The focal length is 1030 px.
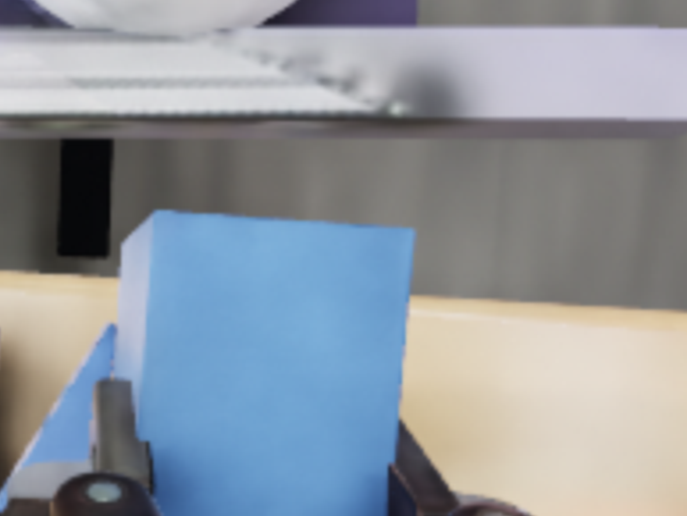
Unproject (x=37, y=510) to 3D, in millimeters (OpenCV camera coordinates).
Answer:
(-37, 31, 120)

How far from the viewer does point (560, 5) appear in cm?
142.7

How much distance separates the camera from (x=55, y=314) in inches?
10.49

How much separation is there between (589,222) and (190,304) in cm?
131.5

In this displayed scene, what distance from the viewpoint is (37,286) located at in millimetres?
266

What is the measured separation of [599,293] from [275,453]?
51.62 inches

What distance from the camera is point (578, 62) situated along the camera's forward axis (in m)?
0.395

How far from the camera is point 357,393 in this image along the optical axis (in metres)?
0.147

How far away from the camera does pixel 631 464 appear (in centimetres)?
30.3

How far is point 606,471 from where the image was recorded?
0.301 meters

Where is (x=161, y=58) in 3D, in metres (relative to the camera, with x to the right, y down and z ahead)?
(-0.064, -0.069, 0.360)

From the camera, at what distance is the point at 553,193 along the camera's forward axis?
141.0 cm

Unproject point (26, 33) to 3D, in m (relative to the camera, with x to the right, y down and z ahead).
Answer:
(-0.110, -0.079, 0.350)

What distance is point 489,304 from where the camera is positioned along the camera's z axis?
0.979 feet
